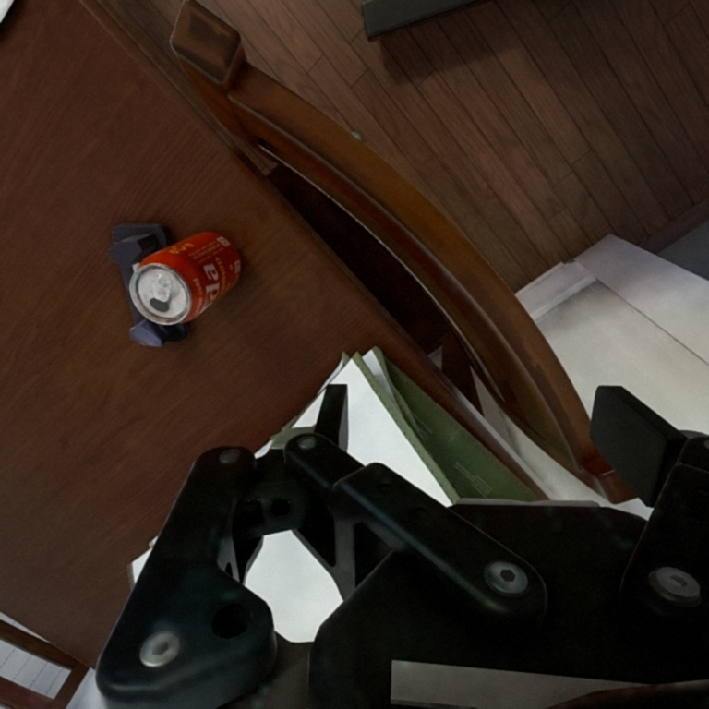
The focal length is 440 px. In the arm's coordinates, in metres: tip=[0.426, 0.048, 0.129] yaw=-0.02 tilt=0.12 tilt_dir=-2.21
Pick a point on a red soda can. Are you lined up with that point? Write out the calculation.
Red soda can: at (190, 271)
Going straight down, the gripper lands at: (437, 270)
Offset right in the picture ~ -0.209 m
Offset up in the picture ~ -0.013 m
Picture right, in the arm's axes = (cos(yaw), sin(yaw)) = (cos(-0.02), sin(-0.02)) = (1.000, -0.020)
Picture up, in the arm's axes = (-sin(yaw), cos(yaw)) = (0.020, 1.000)
Move = offset right * picture right + offset up * picture up = -0.209 * (1.000, -0.020) + (-0.013) * (0.020, 1.000) = (-0.209, -0.009) m
Goal = tip + move = (0.426, 0.048) + (-0.209, -0.009) = (0.217, 0.039) m
Length of the move = sqrt((-0.209)**2 + (-0.009)**2) = 0.209 m
Lined up (within 0.02 m)? 0.209 >= 0.02, so no
